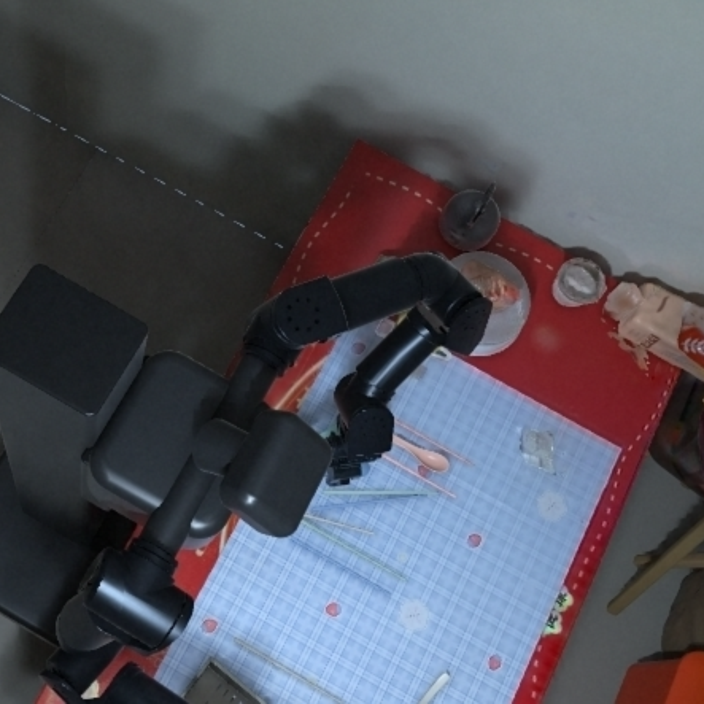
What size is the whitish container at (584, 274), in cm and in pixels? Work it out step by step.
True size ≈ 10.7 cm
Opposite edges: (555, 282), (605, 282)
Apparent size = 605 − 555 = 50 px
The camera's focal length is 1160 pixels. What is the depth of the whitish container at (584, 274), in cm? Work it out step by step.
Distance = focal length × true size ÷ apparent size = 1160 × 10.7 ÷ 50 = 248.2 cm
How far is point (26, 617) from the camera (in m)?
2.62
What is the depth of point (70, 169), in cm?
321.0
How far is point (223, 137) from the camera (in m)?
2.83
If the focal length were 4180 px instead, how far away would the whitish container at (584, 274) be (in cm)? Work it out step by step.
Distance = focal length × true size ÷ apparent size = 4180 × 10.7 ÷ 50 = 894.5 cm
